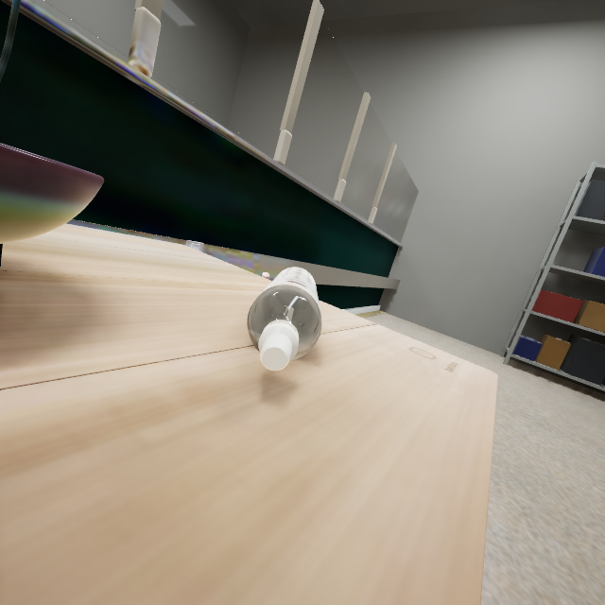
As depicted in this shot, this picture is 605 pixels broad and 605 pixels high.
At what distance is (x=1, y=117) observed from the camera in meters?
0.649

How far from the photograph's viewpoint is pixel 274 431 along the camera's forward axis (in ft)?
0.425

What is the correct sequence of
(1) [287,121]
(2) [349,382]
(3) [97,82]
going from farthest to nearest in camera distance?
(1) [287,121] > (3) [97,82] > (2) [349,382]

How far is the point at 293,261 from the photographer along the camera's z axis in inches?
60.10

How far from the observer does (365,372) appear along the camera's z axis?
0.228m

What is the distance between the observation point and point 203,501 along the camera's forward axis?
0.291 feet

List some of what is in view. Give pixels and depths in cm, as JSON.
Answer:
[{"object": "white patterned container", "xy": [296, 309], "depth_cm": 17.9}]

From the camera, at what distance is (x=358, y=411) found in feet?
0.550

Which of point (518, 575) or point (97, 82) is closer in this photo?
point (518, 575)

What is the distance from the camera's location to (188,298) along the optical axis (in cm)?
28.2

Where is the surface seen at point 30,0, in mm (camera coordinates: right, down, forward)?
(-521, -579, 595)

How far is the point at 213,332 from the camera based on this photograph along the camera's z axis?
0.716ft

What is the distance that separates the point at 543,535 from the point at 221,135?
4.989 feet

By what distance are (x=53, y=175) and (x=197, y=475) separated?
13.5cm

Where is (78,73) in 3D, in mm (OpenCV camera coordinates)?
(-525, -539, 729)

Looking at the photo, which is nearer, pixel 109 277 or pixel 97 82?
pixel 109 277

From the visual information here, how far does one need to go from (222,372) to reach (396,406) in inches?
4.13

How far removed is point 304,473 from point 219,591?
0.154ft
